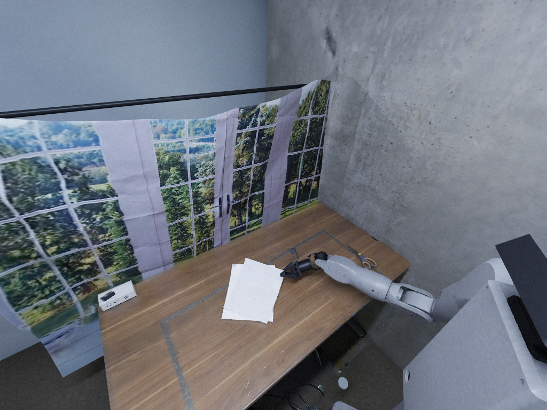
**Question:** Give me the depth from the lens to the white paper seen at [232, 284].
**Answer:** 118.4 cm

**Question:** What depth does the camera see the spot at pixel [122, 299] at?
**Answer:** 107.1 cm

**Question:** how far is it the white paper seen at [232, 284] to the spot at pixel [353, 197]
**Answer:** 93.6 cm

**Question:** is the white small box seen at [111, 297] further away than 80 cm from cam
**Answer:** yes

